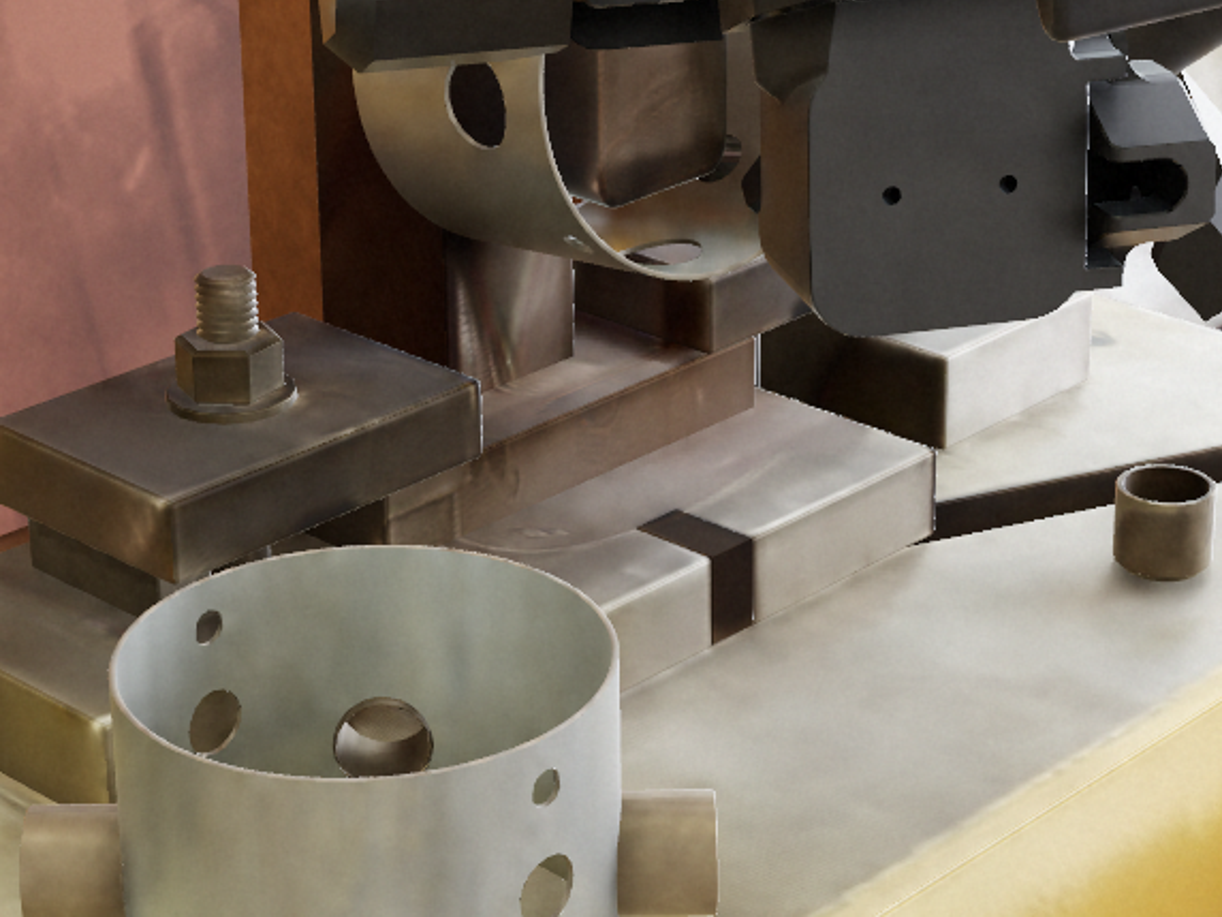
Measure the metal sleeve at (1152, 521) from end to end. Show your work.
True size: about 2.6 cm
Edge pixels: (1113, 520), (1213, 525)
Size in pixels = sqrt((1213 - 1113)^2 + (525 - 520)^2) = 100 px
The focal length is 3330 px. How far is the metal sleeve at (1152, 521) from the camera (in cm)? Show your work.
Depth = focal length * true size / size in pixels = 3330 * 2.6 / 100 = 86.6 cm
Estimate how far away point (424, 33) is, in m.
0.549
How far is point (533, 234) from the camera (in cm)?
80.2
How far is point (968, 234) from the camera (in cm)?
54.6
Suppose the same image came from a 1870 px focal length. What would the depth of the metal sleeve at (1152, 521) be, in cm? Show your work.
Depth = focal length * true size / size in pixels = 1870 * 2.6 / 100 = 48.6 cm
